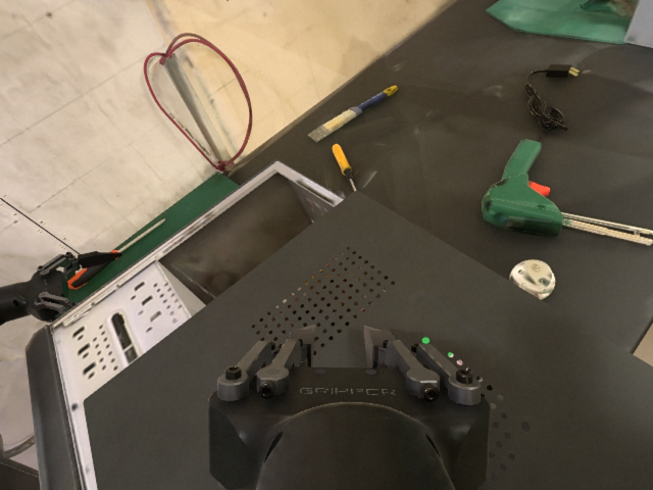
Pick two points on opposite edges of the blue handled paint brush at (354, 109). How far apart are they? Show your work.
Physical size ≈ 24.2 cm
Endpoints: (311, 138), (393, 85)
Size in pixels = sqrt((393 - 311)^2 + (138 - 85)^2) = 98 px
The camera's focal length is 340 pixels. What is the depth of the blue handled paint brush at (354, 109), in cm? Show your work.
Depth = focal length * physical size / size in pixels = 340 * 24.2 / 98 = 84.0 cm
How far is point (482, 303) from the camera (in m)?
0.26
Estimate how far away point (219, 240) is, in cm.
47.4
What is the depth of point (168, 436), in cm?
26.5
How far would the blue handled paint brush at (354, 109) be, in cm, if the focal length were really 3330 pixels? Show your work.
Depth = focal length * physical size / size in pixels = 3330 * 24.2 / 98 = 822.3 cm
